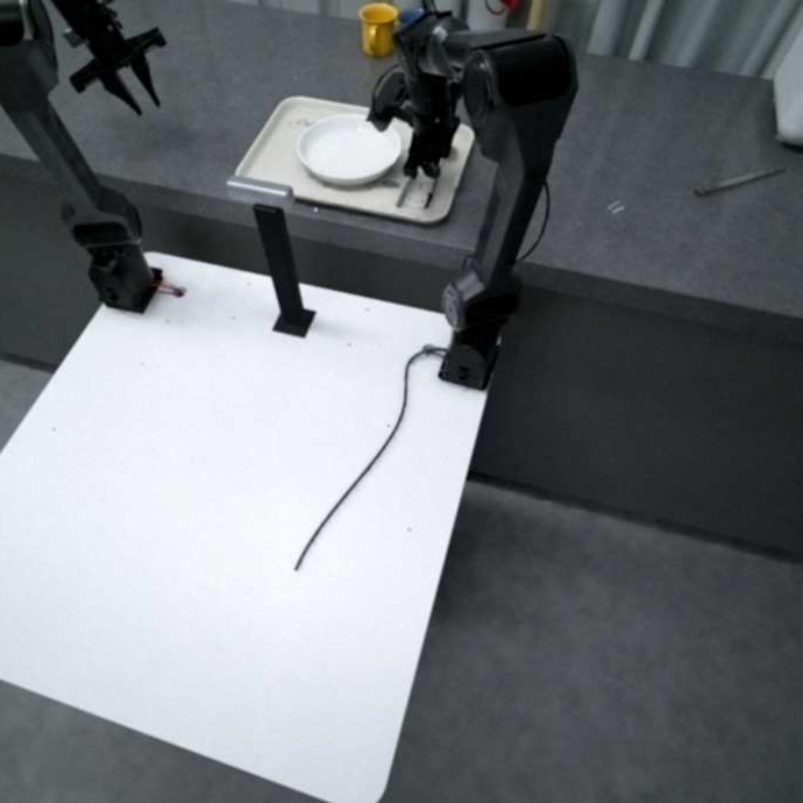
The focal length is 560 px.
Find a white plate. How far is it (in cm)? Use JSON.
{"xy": [366, 154], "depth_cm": 101.0}
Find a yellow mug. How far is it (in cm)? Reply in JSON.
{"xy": [381, 22], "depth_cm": 111.9}
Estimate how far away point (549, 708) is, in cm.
136.6
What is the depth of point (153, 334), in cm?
95.0
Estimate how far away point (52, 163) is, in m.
0.718
